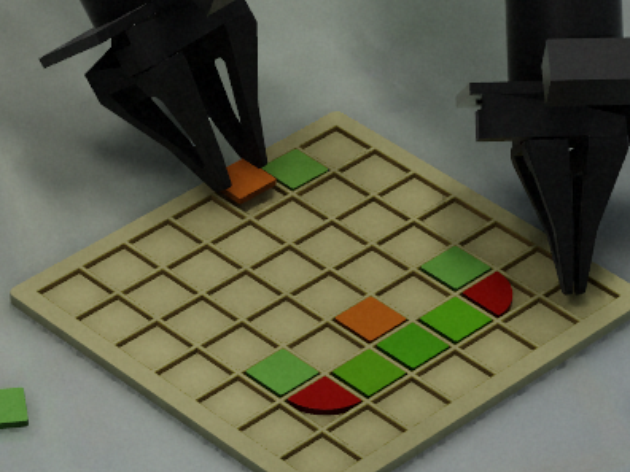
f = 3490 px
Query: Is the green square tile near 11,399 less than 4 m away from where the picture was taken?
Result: Yes
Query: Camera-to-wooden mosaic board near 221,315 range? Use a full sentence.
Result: Seen from the camera, the wooden mosaic board near 221,315 lies at a depth of 1.68 m.
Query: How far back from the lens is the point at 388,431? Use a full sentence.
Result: In this image, the depth of the point at 388,431 is roughly 1.61 m.
